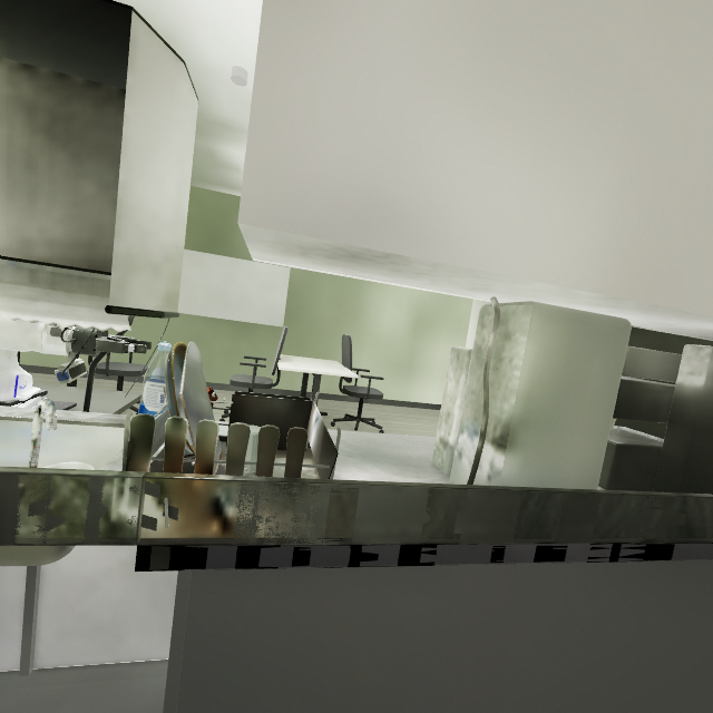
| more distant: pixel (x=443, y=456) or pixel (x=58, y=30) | pixel (x=443, y=456) |
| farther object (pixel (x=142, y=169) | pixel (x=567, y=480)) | pixel (x=567, y=480) |
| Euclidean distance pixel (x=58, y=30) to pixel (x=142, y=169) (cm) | 22.3 |
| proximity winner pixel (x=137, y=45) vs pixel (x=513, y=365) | pixel (x=137, y=45) |
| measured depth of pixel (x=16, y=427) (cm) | 91.1 |
